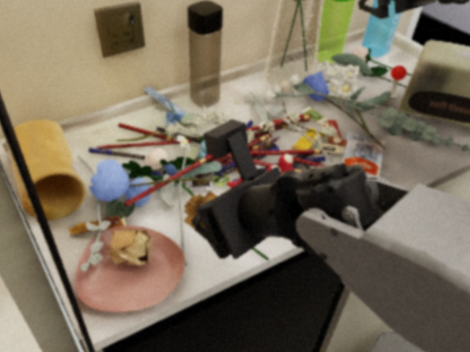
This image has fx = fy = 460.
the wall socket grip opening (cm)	8.8
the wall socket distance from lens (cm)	84.5
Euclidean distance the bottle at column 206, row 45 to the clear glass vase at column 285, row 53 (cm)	18.7
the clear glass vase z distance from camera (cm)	95.3
